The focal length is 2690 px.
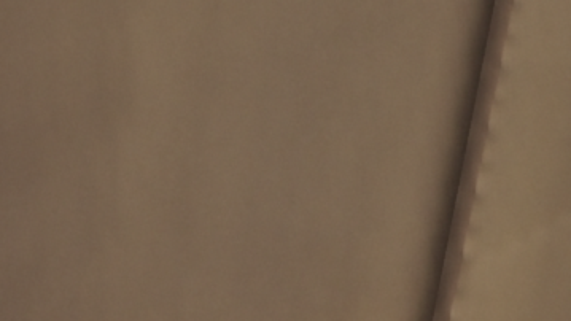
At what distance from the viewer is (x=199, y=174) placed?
25.88 inches

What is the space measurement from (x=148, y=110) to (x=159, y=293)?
0.188 ft

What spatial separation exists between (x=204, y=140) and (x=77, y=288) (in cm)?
4.9

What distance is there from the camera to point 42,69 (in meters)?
0.619

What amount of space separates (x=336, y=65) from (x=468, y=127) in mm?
48

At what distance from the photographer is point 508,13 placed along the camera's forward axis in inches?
25.99

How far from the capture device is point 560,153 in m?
0.694

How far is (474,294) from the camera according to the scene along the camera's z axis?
711mm

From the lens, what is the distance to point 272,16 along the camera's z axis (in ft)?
2.095

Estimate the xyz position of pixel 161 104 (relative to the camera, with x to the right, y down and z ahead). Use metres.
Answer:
(-0.029, -0.013, 0.640)

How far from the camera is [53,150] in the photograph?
2.080 ft

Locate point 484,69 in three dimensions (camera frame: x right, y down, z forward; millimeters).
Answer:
(50, -23, 675)

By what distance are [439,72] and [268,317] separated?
0.260 feet

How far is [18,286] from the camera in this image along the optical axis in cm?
65.4

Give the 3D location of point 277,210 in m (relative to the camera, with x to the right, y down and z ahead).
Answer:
(-0.002, 0.013, 0.675)

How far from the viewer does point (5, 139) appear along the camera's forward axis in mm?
626
